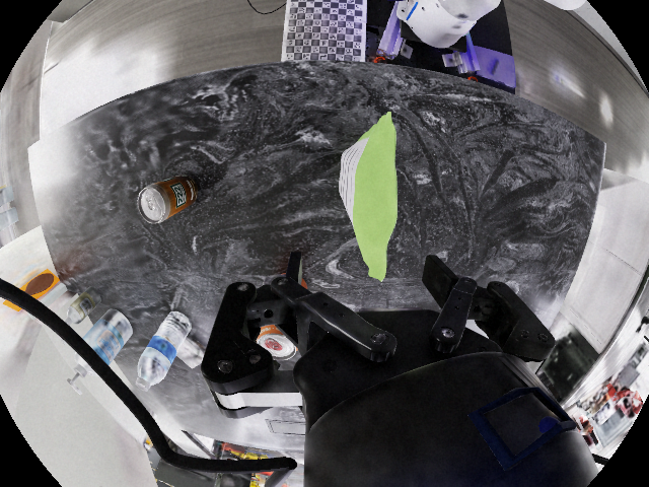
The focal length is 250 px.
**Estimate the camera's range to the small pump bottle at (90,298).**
449mm

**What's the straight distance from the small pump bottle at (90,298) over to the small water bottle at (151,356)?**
331mm

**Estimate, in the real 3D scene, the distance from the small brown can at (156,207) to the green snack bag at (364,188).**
282mm

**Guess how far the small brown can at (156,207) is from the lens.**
290mm

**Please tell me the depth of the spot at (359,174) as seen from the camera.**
231mm

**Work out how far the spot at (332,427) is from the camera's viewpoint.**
44mm

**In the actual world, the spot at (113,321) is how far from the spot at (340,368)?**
715mm

